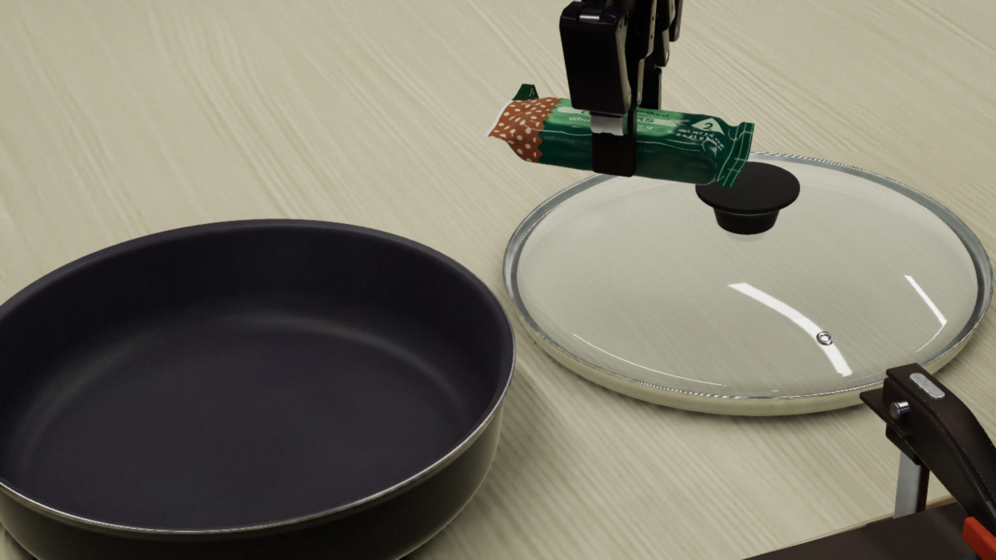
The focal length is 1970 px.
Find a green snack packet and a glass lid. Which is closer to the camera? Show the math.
Green snack packet: pixel (668, 156), depth ≈ 97.1 cm
Glass lid: pixel (883, 264), depth ≈ 108.5 cm
Compare the depths: 97.1 < 108.5
Closer: green snack packet
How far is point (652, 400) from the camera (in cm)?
103.1
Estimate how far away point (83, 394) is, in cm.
105.1
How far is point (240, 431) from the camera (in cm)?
101.8
